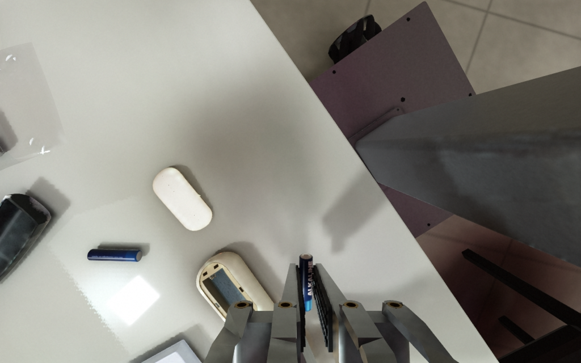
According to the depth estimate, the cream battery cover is 20.4 cm from the camera.
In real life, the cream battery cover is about 6.1 cm long.
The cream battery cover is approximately 2.9 cm in width.
